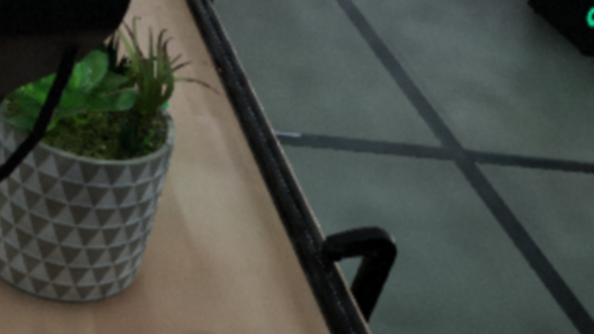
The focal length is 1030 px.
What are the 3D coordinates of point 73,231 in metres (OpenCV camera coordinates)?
(-0.158, 0.045, 0.720)

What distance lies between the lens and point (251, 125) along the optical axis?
40.74 inches

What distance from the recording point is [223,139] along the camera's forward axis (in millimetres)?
1035

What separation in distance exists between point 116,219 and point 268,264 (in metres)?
0.19

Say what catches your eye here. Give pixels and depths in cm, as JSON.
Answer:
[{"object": "green plant", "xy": [122, 137], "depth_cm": 71.1}]

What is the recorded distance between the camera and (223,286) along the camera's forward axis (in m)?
0.83

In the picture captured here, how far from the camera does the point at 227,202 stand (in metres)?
0.94

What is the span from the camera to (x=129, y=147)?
28.11 inches

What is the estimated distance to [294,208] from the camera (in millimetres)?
927

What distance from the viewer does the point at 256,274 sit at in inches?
33.90

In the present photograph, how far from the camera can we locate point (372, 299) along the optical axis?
920 millimetres

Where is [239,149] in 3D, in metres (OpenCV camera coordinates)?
(-0.057, -0.017, 1.027)

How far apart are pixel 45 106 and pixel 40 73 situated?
0.047 ft
